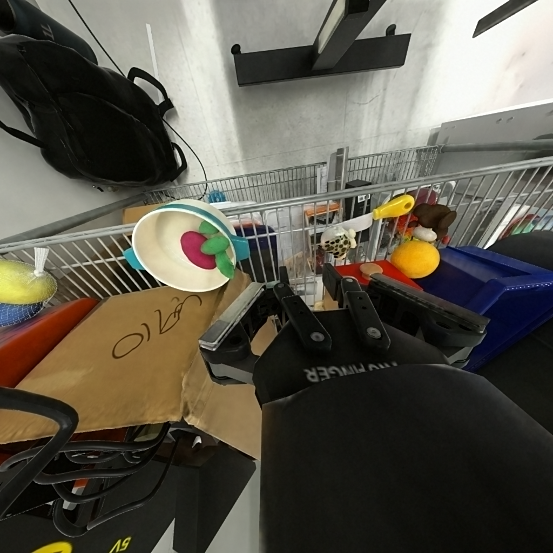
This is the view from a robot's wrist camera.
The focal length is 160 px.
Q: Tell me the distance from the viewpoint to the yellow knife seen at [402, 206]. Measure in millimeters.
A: 245 mm
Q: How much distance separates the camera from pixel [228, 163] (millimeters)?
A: 809 mm
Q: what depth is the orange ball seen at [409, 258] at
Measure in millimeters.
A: 268 mm
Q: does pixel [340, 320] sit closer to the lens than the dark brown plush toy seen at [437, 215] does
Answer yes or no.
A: yes
